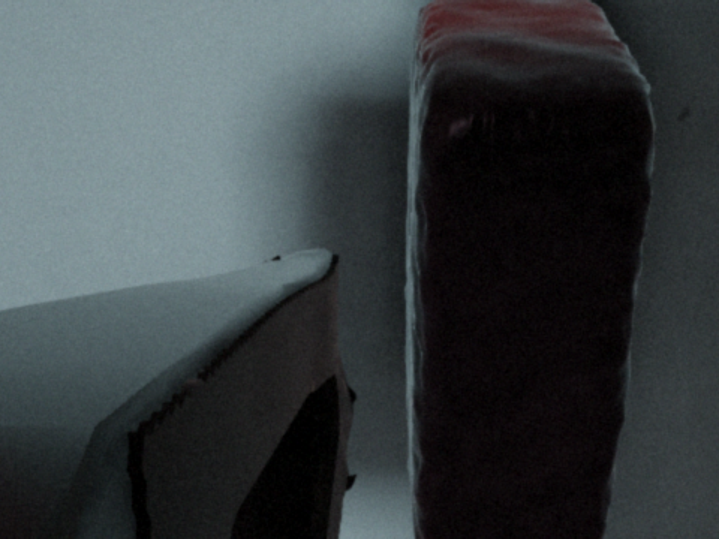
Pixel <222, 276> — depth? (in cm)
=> roughly 7.4 centimetres
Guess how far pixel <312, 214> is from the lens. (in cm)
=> roughly 15.6 centimetres
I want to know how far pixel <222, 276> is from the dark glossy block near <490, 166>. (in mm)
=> roughly 42 millimetres
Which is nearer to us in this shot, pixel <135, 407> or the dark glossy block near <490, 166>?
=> pixel <135, 407>
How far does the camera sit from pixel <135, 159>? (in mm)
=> roughly 153 millimetres
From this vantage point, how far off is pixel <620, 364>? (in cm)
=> roughly 12.0 centimetres
